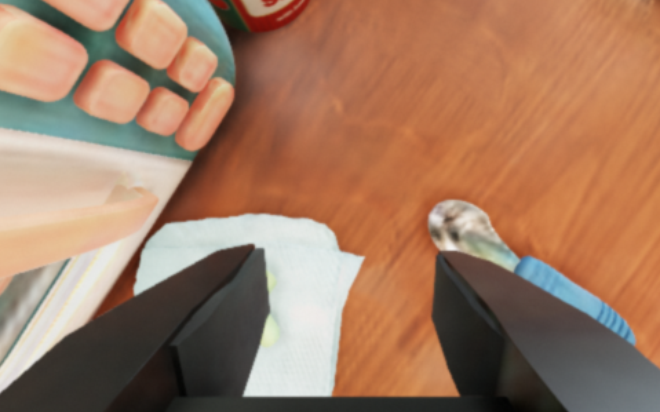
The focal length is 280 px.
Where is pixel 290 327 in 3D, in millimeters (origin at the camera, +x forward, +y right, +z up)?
(155, -20, -63)

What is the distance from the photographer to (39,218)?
0.255 ft

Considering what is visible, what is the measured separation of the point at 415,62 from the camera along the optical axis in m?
0.14

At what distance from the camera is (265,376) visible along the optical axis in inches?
6.20

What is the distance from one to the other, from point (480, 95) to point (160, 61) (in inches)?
5.87

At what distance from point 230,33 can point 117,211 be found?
0.11 meters

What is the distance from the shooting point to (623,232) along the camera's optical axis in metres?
0.14

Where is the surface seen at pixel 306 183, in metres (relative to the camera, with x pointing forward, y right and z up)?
(0.153, -0.012, 0.014)

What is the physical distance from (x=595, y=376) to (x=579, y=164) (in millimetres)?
162

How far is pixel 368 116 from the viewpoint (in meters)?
0.15

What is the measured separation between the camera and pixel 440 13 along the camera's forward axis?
141mm

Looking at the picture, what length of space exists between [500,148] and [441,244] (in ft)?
0.21

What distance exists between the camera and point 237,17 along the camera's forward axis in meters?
0.14

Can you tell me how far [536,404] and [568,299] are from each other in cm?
13.7

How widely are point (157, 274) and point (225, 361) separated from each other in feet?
0.41

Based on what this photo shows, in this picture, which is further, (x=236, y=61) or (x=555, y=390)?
(x=236, y=61)

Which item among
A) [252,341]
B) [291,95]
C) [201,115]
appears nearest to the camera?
[252,341]

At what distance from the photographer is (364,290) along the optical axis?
156 millimetres

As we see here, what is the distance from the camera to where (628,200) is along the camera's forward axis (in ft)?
0.47

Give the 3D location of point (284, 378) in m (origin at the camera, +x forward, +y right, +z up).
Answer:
(0.157, -0.023, -0.091)

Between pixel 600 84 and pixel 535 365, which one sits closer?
pixel 535 365

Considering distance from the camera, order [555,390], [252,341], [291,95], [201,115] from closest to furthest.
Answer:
[555,390], [252,341], [201,115], [291,95]

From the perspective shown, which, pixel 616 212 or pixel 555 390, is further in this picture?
pixel 616 212
